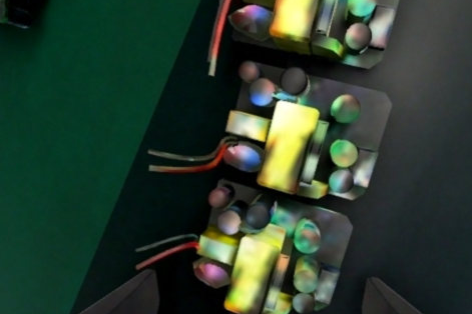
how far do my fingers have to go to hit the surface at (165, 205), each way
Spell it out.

Left thirty-eight millimetres, up twelve millimetres, forward thirty millimetres

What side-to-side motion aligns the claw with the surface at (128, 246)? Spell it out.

Left fifty-four millimetres

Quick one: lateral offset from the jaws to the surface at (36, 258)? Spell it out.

Left one hundred millimetres

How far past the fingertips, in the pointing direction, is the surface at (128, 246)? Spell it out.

Twenty-seven millimetres

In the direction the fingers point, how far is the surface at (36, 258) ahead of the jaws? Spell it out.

Thirty-three millimetres

